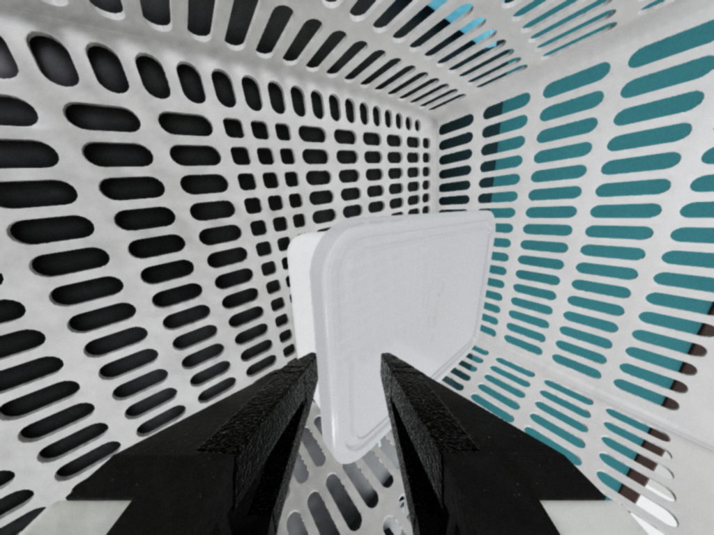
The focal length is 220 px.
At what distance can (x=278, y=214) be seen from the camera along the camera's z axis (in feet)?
0.48

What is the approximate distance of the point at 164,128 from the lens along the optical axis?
10.6 cm

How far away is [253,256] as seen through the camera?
0.462ft

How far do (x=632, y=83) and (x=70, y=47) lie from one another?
1.922 ft

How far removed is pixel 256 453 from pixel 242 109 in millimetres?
155

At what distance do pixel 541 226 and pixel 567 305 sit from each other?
309mm

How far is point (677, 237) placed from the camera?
31.9 centimetres

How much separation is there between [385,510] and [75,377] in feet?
0.62

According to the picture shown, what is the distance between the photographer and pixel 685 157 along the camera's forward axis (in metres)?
0.14

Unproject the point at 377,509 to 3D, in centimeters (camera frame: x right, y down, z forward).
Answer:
(1.3, 15.8, 14.2)

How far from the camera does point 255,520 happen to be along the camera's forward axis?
0.07 metres

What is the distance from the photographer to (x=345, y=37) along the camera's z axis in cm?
11.5

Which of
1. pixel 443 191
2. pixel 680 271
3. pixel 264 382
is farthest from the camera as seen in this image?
pixel 443 191

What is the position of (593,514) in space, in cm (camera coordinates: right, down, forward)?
(4.2, 4.4, 3.9)

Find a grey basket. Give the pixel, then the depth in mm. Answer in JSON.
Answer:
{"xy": [696, 513], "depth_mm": 135}

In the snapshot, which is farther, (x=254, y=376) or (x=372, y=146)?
(x=372, y=146)

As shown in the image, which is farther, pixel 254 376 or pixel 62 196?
pixel 254 376

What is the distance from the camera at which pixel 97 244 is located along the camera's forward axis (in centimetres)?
9.7
